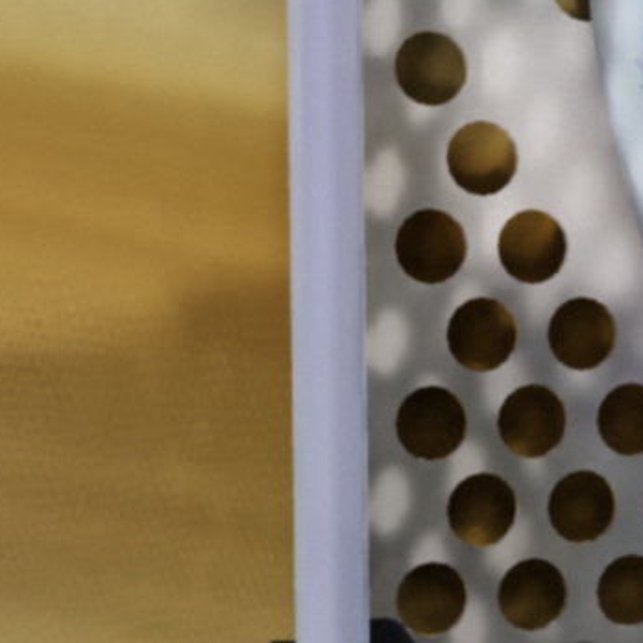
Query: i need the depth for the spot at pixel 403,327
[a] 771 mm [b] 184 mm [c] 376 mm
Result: [b] 184 mm
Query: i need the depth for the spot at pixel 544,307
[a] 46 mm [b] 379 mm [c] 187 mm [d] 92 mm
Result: [c] 187 mm
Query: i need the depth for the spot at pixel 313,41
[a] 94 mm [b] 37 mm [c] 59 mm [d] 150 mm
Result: [a] 94 mm
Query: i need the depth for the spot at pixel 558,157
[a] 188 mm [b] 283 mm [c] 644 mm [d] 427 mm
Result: [a] 188 mm
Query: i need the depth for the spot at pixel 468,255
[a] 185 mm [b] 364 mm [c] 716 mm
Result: [a] 185 mm
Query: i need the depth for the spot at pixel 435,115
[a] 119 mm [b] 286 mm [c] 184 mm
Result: [c] 184 mm
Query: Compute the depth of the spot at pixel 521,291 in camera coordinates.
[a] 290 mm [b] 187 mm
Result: [b] 187 mm
